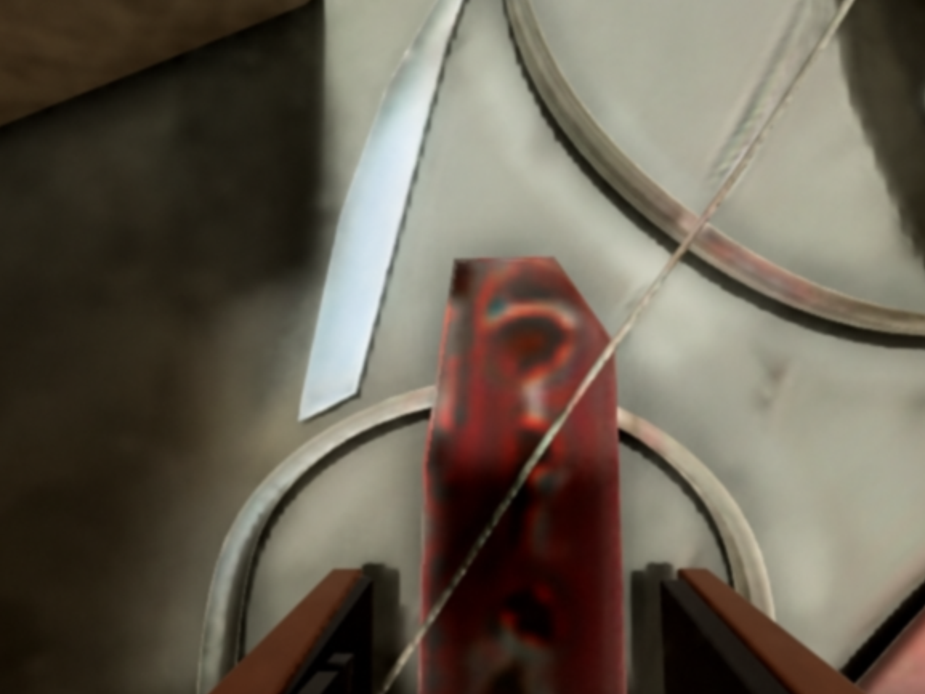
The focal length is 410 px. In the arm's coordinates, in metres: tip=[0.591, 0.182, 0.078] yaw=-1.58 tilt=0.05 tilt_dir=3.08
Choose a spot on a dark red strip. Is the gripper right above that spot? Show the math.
Dark red strip: at (561, 613)
Going straight down, the gripper lands at: (517, 630)
Offset right in the picture: about 0.007 m
Offset up in the picture: about 0.003 m
Picture right, in the arm's axes = (cos(yaw), sin(yaw)) = (cos(-1.58), sin(-1.58)) = (-0.009, -1.000)
Picture up, in the arm's axes = (-sin(yaw), cos(yaw)) = (1.000, -0.009)
Move = offset right * picture right + offset up * picture up = 0.007 * (-0.009, -1.000) + 0.003 * (1.000, -0.009) = (0.003, -0.007) m
Target = tip + move = (0.591, 0.182) + (0.003, -0.007) = (0.594, 0.175) m
Distance to move = sqrt(0.003^2 + (-0.007)^2) = 0.008 m
Lined up (within 0.02 m)? 0.008 < 0.02, so yes
